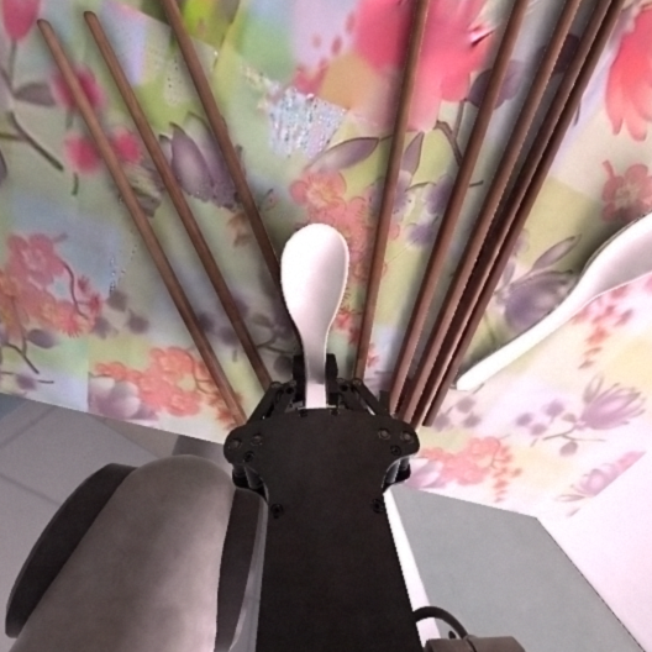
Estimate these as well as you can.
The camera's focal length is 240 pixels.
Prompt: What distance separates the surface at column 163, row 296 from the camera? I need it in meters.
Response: 0.145 meters.

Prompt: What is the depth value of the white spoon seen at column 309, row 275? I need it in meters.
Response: 0.141 meters.

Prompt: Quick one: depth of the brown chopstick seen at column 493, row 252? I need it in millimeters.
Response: 152 millimeters.

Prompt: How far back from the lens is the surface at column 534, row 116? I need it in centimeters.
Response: 13.3 centimeters.

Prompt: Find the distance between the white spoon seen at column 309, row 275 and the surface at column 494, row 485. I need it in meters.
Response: 0.276 meters.

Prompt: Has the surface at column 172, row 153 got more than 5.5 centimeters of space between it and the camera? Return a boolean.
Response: True

